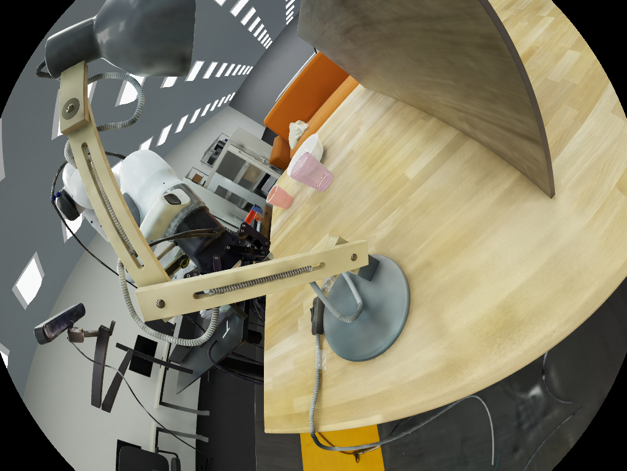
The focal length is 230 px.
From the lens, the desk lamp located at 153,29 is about ten centimetres away.
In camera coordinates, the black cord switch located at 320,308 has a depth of thirty-five centimetres.
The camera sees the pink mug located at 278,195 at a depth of sixty-seven centimetres.
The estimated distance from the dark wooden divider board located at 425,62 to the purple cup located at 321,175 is thirty-seven centimetres.
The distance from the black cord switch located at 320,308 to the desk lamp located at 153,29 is forty centimetres.
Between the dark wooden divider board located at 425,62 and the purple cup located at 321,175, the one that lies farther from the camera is the purple cup.
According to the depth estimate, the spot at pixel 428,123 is thirty-four centimetres from the camera.
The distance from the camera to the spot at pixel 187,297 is eighteen centimetres.
